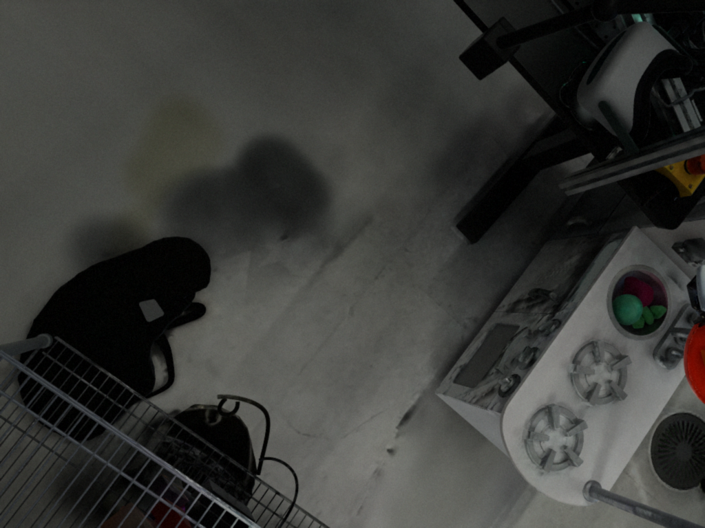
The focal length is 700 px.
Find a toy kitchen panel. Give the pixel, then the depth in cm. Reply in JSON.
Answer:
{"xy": [560, 275], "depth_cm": 165.8}

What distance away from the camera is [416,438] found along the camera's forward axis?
5.987 ft

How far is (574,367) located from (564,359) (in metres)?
0.03

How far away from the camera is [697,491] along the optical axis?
2.05 metres

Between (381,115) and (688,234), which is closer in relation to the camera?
(688,234)

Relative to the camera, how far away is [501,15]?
1.16m

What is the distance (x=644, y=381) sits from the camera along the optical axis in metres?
1.50

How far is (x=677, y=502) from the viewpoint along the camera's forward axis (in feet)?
6.66

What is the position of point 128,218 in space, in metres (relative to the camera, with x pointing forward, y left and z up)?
(1.660, 0.532, 0.109)

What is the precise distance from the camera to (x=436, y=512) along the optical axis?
71.97 inches

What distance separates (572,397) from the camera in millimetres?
1452

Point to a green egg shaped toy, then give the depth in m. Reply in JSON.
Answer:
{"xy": [622, 310], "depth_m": 1.478}

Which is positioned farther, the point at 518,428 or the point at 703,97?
the point at 518,428

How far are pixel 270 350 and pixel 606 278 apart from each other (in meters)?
0.80

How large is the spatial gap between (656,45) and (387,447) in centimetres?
115.3

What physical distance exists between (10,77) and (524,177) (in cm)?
130.6

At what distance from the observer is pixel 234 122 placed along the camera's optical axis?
1742 mm

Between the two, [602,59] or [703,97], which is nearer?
[602,59]

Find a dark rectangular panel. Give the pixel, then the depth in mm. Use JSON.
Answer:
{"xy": [487, 357], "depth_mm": 1671}

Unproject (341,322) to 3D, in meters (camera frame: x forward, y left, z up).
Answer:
(1.788, 0.027, -0.149)
